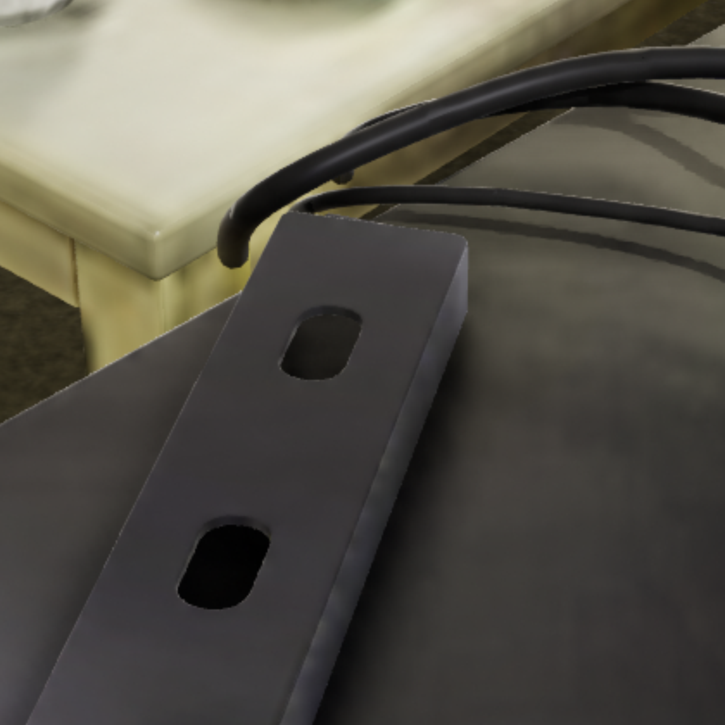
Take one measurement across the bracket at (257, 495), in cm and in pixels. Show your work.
True span ≈ 3.4 cm
Opposite edges: (162, 449), (376, 553)
Span in pixels = √((376 - 162)² + (553 - 449)²) = 238 px
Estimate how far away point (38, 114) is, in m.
1.07
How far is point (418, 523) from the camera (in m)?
0.39
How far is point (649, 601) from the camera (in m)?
0.37
